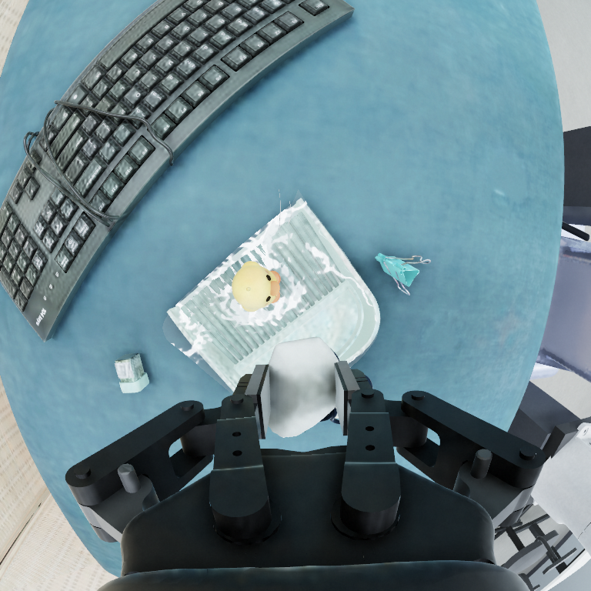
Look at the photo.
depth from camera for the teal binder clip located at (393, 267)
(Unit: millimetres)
~219 mm
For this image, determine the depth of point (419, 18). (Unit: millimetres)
~191 mm
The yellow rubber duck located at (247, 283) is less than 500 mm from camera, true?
yes
